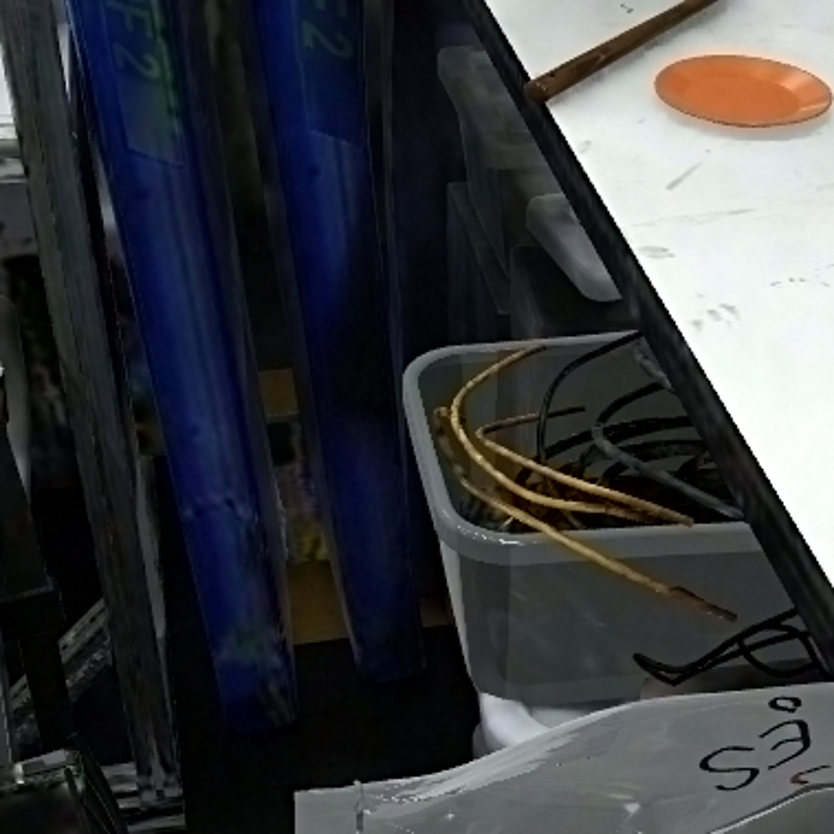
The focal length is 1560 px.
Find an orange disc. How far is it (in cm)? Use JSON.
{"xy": [784, 93], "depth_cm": 88.5}
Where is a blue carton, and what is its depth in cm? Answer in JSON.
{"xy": [172, 205], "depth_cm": 130.8}
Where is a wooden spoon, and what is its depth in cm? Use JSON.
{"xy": [606, 53], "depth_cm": 90.4}
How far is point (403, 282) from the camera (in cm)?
162.3
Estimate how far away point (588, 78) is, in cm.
90.2
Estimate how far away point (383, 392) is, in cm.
148.8
